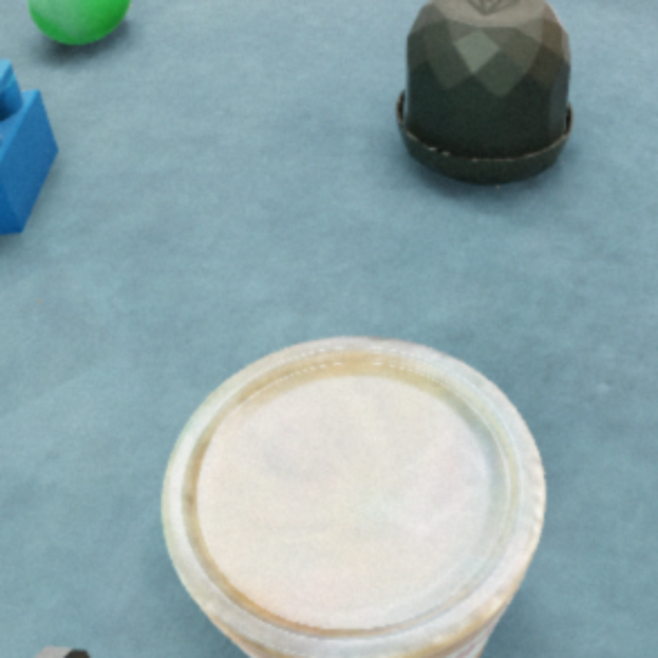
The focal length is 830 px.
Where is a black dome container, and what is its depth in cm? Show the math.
Position in the image: (468, 95)
Opposite edges: (405, 69), (570, 69)
Apparent span = 570 - 405 = 165 px
Real span ~ 7.0 cm
Distance = focal length * real span / apparent span = 830 * 7.0 / 165 = 35.2 cm
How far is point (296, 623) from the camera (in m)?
0.161
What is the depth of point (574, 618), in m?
0.229
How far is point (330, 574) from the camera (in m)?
0.169
